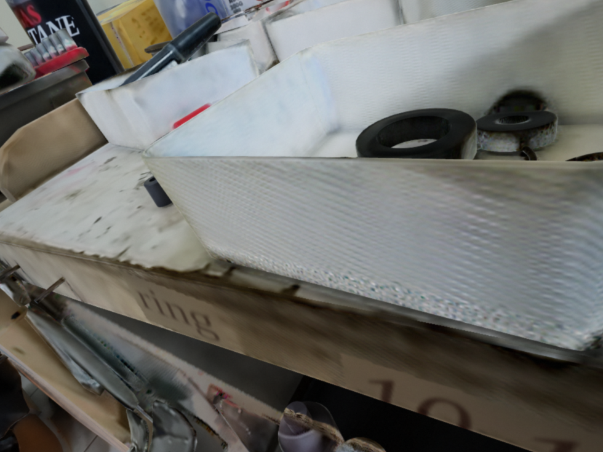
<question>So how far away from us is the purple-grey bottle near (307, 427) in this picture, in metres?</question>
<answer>0.330 m</answer>
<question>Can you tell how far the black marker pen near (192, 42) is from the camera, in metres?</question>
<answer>0.298 m</answer>
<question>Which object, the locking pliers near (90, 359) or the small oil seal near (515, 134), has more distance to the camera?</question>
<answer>the locking pliers</answer>
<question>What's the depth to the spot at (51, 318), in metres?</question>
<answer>0.261 m</answer>
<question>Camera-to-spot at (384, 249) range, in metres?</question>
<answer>0.073 m</answer>
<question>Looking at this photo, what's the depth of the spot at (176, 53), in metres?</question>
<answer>0.294 m</answer>
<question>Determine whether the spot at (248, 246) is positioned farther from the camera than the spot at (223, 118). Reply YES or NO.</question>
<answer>NO</answer>
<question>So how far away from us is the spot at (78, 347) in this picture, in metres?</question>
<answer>0.272 m</answer>
